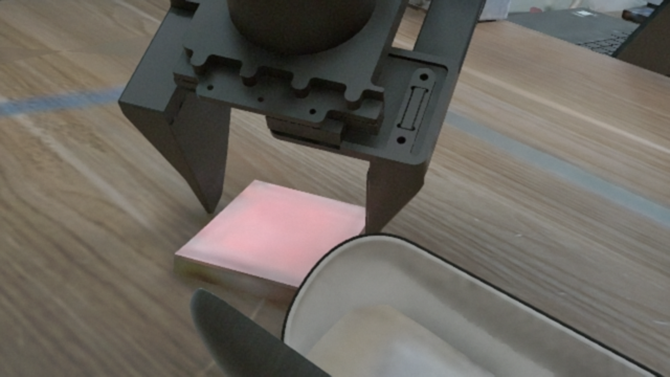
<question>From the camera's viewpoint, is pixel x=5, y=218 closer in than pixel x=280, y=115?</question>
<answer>No</answer>
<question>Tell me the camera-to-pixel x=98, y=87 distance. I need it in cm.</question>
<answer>54.8 cm</answer>
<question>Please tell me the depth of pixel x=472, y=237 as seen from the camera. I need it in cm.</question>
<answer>43.0 cm</answer>
